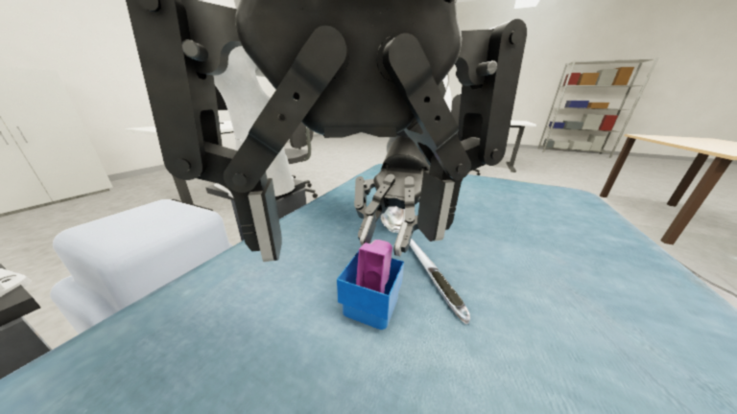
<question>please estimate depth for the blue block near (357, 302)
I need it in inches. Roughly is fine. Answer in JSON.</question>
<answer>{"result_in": 10}</answer>
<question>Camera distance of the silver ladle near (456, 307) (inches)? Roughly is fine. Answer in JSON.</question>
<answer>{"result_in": 11}</answer>
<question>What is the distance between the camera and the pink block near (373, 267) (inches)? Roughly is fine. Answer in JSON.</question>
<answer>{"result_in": 11}</answer>
